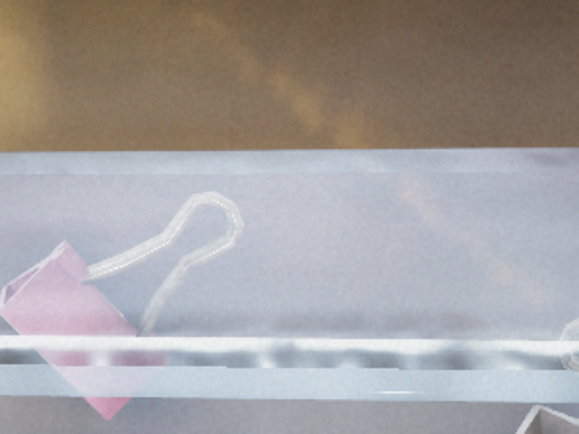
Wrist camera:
Work out how far pixel <186, 76> is from the camera's viewpoint. Answer in millimeters.
Looking through the camera, pixel <186, 76> is about 121 millimeters away.
Measure pixel <552, 123> to pixel <8, 8>, straight line. Answer in millimeters.
The distance of pixel <552, 123> from pixel <8, 8> is about 51 millimeters.
Where along the depth axis is pixel <182, 14>, counting from the camera? Answer in millimeters.
In camera coordinates, pixel <182, 14> has a depth of 119 millimeters.
Please tell me the depth of pixel <258, 134> as seen from the camera. Answer in millimeters.
From the lens, pixel <258, 134> is about 124 millimeters away.
Guess how far pixel <552, 123> is from the lens. Answer in millimeters.
In this image, the depth of pixel <552, 123> is roughly 123 millimeters.
Estimate the distance that separates pixel <182, 14> and pixel <88, 12>. Answer in millimeters.
distance from pixel <182, 14> to pixel <88, 12> is roughly 9 millimeters
